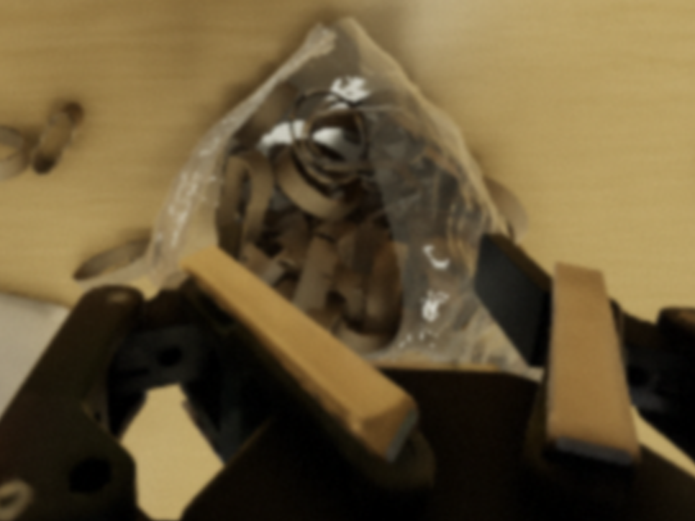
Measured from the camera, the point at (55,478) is 2.7 inches away.
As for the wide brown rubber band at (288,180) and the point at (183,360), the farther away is the wide brown rubber band at (288,180).
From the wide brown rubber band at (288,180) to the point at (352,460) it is 6.2 inches.
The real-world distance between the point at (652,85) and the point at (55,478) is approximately 11.2 inches.
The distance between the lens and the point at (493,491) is 3.3 inches.
